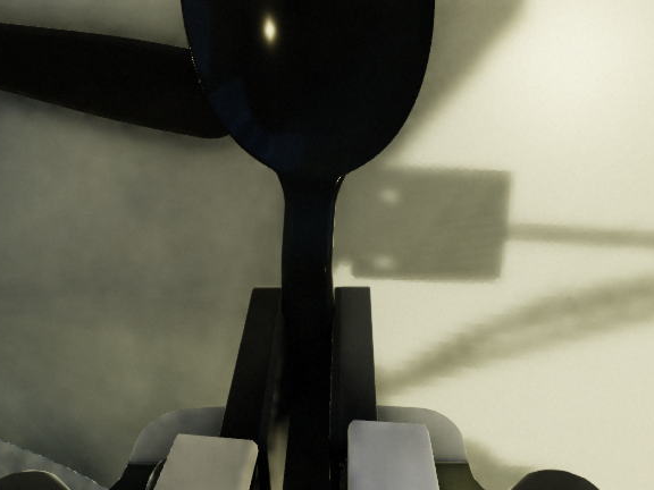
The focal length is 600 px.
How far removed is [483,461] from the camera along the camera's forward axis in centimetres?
17.5

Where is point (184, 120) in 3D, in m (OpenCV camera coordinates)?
(-0.032, -0.028, 0.135)

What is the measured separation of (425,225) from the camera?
5.67 inches

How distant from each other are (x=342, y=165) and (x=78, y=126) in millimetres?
78

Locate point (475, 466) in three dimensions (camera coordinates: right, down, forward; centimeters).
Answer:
(4.4, 6.6, 17.6)

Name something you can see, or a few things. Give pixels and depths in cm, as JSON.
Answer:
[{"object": "black knife", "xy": [1, 64], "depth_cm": 13.4}]

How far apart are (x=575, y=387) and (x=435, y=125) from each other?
3.23 inches

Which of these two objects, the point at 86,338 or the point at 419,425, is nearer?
the point at 419,425

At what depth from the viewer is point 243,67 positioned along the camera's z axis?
0.096 meters

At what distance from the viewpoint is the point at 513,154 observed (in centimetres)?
13.4

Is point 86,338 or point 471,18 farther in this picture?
point 86,338

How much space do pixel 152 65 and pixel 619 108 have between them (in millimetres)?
100

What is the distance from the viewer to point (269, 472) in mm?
83

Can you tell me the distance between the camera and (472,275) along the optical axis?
14.8 centimetres

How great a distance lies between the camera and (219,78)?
3.75 inches

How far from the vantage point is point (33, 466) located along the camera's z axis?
0.564 ft

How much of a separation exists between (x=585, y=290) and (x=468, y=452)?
6.1cm

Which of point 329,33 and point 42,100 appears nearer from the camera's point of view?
point 329,33
